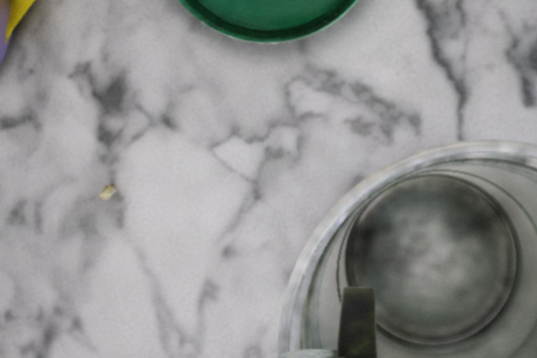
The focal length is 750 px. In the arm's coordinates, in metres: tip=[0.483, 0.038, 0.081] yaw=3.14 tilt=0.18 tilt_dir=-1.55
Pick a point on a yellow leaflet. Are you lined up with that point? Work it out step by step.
Yellow leaflet: at (19, 4)
Spot straight below the gripper: (424, 249)
Gap right in the image ≈ -0.159 m
Gap up in the image ≈ 0.084 m
Image right, in the arm's axes = (cos(yaw), sin(yaw)) = (cos(3.14), sin(3.14)) = (-1.000, 0.002)
Image up, in the arm's axes = (-sin(yaw), cos(yaw)) = (-0.002, -1.000)
Move = gap right × image right + gap up × image up = -0.159 × (-1.000, 0.002) + 0.084 × (-0.002, -1.000) = (0.159, -0.084) m
Target = tip + move = (0.483, 0.038) + (0.159, -0.084) = (0.642, -0.046) m
Distance to move = √(0.159² + (-0.084)²) = 0.180 m
Lined up (within 0.02 m)? 0.180 ≥ 0.02, so no
